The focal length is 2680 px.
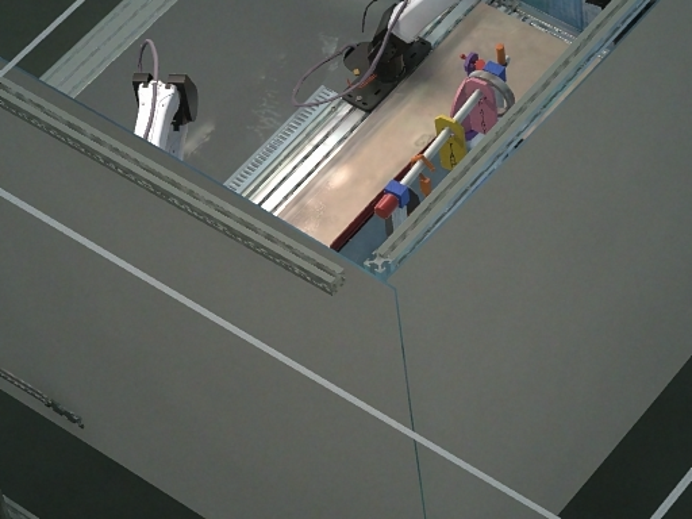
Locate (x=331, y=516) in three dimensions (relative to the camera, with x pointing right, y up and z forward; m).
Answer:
(-0.022, -0.401, 4.183)

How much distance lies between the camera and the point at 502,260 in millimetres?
3777

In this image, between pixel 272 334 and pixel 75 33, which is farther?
pixel 75 33

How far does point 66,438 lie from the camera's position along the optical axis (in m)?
5.50

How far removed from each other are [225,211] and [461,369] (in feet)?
1.47

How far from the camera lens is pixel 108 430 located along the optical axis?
14.941ft

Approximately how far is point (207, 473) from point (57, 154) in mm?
712

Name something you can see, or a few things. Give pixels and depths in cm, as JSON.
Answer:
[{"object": "rail", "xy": [384, 203], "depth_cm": 434.6}]

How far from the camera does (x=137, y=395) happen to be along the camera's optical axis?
4.37 meters

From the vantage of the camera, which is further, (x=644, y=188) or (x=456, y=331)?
(x=644, y=188)

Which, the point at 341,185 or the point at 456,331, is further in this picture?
the point at 341,185

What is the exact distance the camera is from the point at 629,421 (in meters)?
4.54

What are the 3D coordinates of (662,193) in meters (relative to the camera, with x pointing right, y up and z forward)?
(0.490, 0.101, 4.145)

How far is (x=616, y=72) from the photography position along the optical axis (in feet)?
12.44

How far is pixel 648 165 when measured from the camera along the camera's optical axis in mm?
4041

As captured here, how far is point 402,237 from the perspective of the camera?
11.762ft

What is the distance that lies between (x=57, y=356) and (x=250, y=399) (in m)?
0.52

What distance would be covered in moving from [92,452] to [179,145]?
1.09m
